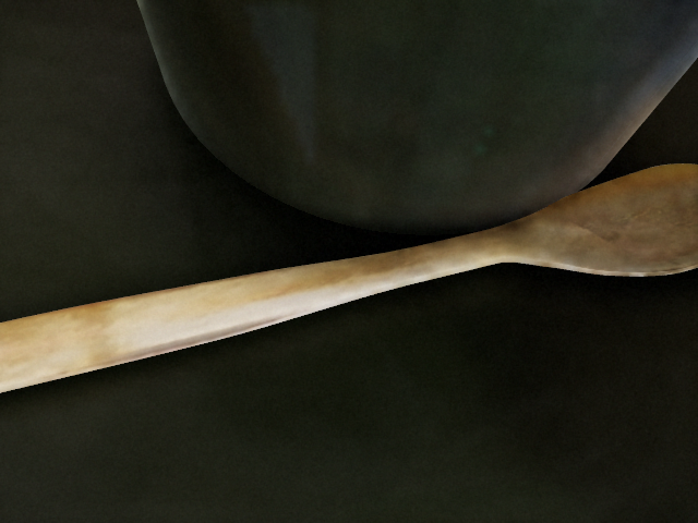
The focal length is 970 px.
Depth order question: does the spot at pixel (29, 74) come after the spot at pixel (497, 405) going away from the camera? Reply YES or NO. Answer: YES
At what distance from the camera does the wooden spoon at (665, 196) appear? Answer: ~314mm
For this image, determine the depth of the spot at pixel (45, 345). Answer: ~263mm
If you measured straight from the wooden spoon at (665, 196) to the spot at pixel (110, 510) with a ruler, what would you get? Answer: ~195mm
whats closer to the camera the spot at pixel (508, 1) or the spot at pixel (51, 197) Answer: The spot at pixel (508, 1)
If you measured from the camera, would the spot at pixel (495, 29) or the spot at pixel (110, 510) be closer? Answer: The spot at pixel (495, 29)
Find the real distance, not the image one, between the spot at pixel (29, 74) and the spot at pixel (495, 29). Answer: ~182mm
